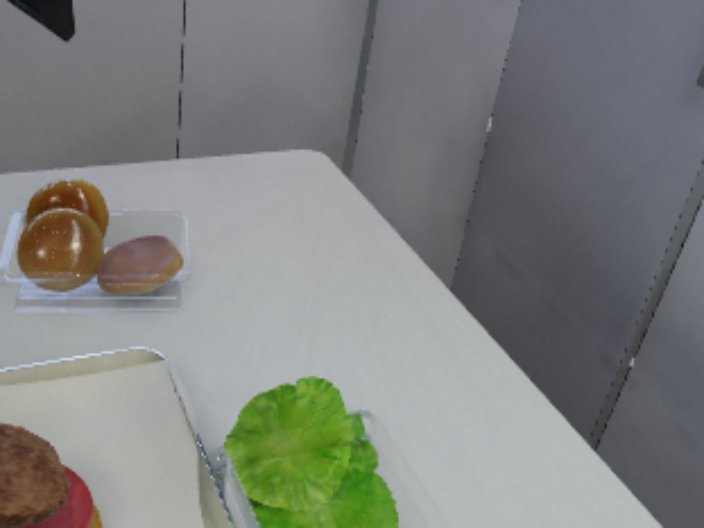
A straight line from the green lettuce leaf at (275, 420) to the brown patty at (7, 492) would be 20.1 cm long.
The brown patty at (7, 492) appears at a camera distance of 53.7 cm.
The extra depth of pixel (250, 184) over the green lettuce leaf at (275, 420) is 49.3 cm.
